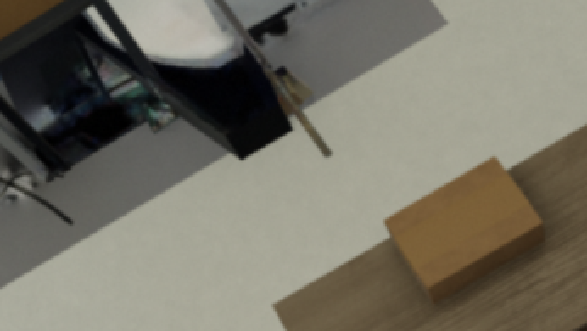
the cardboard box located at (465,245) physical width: 0.15 m.
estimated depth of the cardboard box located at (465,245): 1.24 m.
